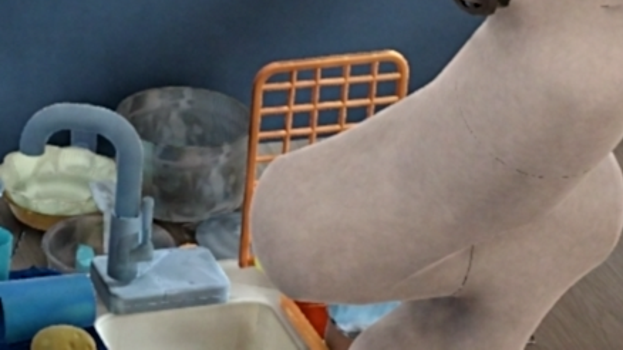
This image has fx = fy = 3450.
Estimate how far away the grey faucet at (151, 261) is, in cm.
261.4
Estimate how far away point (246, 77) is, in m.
3.09
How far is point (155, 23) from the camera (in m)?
3.03
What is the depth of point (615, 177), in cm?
227.0
